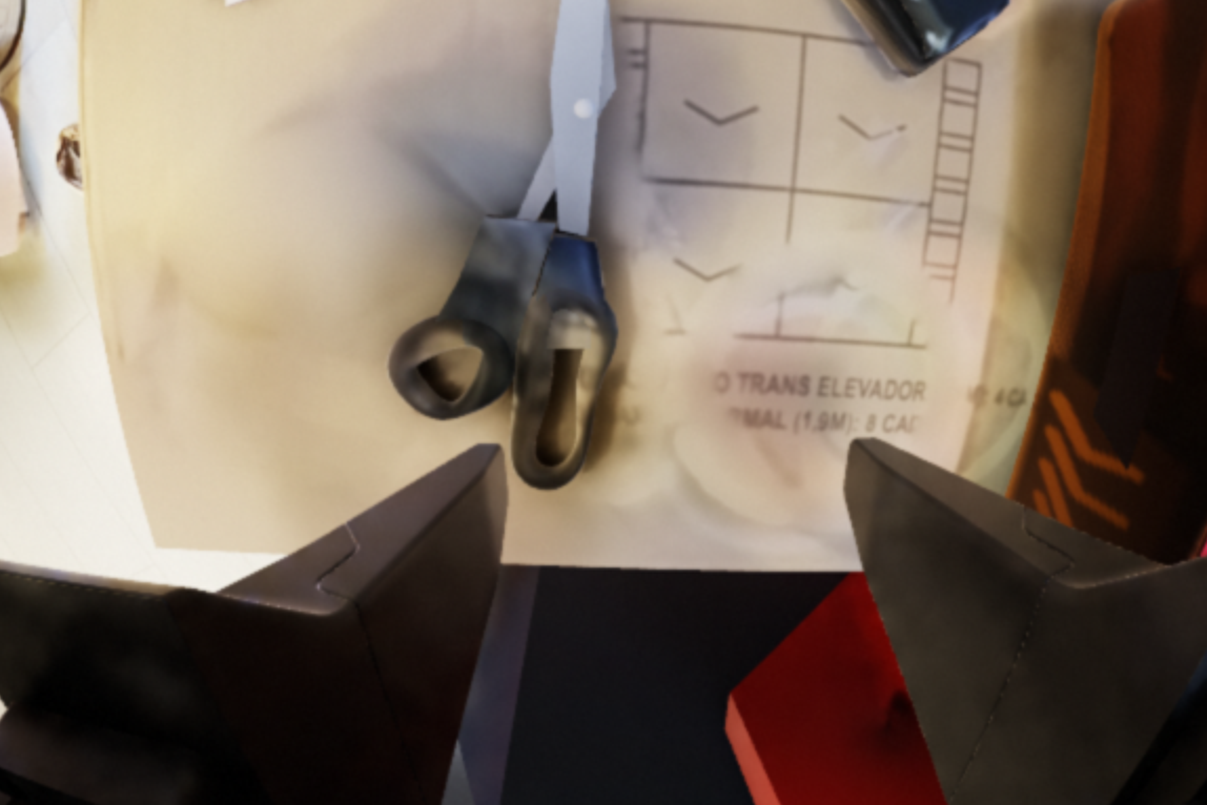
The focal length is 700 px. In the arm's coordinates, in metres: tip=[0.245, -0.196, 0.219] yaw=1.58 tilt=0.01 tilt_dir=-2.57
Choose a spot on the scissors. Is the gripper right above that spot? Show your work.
Scissors: pixel (518, 320)
Going straight down, the gripper lands at: (654, 288)
Error right in the image ≈ -0.042 m
Error up in the image ≈ -0.008 m
Image right, in the arm's axes = (cos(yaw), sin(yaw)) = (cos(1.58), sin(1.58)) = (-0.009, 1.000)
Image up, in the arm's axes = (-sin(yaw), cos(yaw)) = (-1.000, -0.009)
Move = error right × image right + error up × image up = -0.042 × (-0.009, 1.000) + (-0.008) × (-1.000, -0.009) = (0.008, -0.042) m
Target = tip + move = (0.245, -0.196) + (0.008, -0.042) = (0.253, -0.238) m
Distance to move = √(0.008² + (-0.042)²) = 0.043 m
Lined up (within 0.02 m)? 0.043 ≥ 0.02, so no
